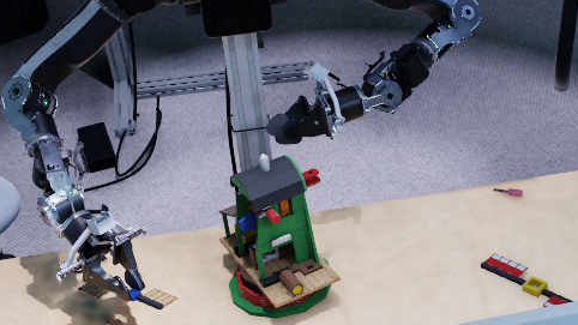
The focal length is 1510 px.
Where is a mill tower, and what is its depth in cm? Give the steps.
Location: (295, 221)
Opposite edges: (255, 245), (312, 231)
Size in the image = √((312 - 255)² + (245 - 231)²) = 59 px
True size ≈ 9.7 cm
Distance from the camera = focal length × true size / size in the image = 1510 × 9.7 / 59 = 248.3 cm
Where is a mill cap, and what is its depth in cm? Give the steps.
Location: (281, 184)
Opposite edges: (243, 193), (297, 166)
Size in the image = √((297 - 243)² + (193 - 166)²) = 60 px
True size ≈ 9.7 cm
Distance from the camera = focal length × true size / size in the image = 1510 × 9.7 / 60 = 244.1 cm
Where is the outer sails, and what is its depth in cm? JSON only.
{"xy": [495, 264], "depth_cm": 252.6}
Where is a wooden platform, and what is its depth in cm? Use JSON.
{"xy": [283, 281], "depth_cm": 244.2}
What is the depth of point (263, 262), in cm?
250.3
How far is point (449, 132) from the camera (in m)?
4.152
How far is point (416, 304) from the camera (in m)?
2.475
